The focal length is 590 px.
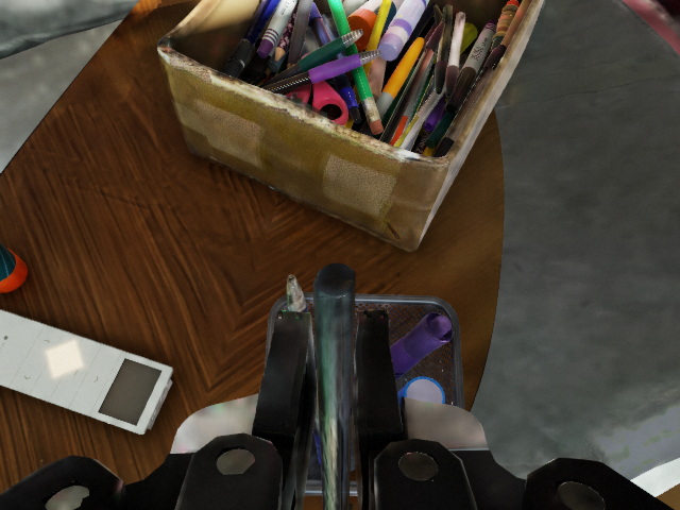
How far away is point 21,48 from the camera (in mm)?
953

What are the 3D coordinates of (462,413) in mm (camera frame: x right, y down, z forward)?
(19, 25, 91)

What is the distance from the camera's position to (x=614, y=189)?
1.020 m

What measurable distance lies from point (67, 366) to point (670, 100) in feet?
3.649

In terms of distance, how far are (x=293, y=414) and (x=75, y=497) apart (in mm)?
30

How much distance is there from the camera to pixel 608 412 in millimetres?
862

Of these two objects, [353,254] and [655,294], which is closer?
[353,254]

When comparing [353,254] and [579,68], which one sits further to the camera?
[579,68]

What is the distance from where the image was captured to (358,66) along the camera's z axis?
1.370 ft

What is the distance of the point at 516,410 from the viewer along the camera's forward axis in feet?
2.853

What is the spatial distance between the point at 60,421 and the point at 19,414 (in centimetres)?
2.6

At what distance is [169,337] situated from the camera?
1.310 feet

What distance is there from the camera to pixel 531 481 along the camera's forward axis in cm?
7.2

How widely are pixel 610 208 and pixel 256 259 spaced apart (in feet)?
2.573

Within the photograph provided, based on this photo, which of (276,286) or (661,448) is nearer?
(276,286)

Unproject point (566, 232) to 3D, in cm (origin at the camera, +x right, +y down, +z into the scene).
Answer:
(38.1, -3.8, 98.5)

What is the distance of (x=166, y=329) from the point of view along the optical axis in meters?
0.402
